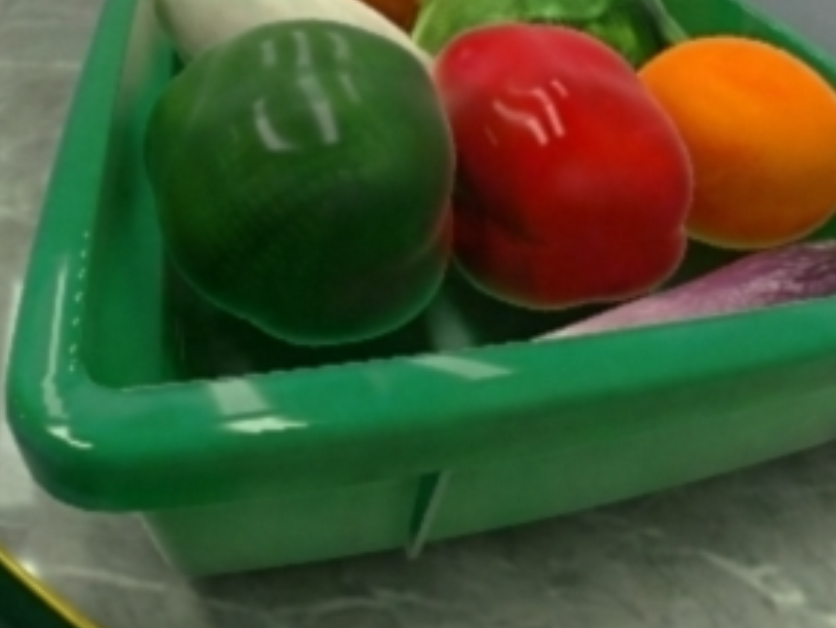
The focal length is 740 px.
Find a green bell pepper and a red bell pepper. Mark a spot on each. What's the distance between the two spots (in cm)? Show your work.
Green bell pepper: pixel (255, 179), depth ≈ 13.3 cm
Red bell pepper: pixel (536, 205), depth ≈ 16.3 cm
Gap in the image plane ≈ 5.6 cm
Depth gap = 16.3 - 13.3 = 3.0 cm
Total distance = √(gap in the image plane² + depth gap²) = √(5.6² + 3.0²) = 6.4 cm
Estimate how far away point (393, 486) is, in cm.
12.4
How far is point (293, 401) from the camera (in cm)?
9.3
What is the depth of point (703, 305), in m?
0.16
